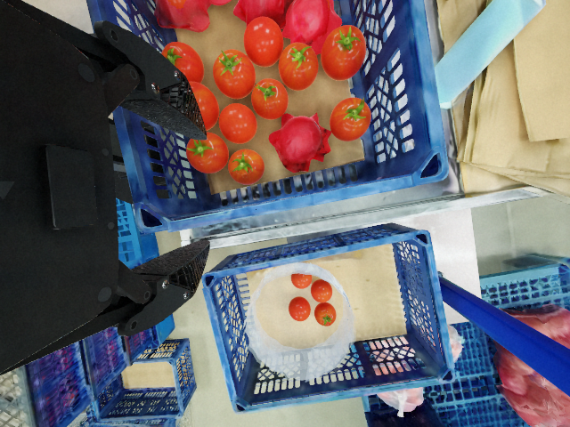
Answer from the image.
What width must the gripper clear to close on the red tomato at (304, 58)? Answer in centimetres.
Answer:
5.7 centimetres
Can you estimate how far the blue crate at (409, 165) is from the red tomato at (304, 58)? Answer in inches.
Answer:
8.0 inches
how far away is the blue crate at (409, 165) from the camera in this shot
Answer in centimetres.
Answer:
26.0 centimetres
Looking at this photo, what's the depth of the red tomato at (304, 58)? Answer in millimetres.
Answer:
292 millimetres
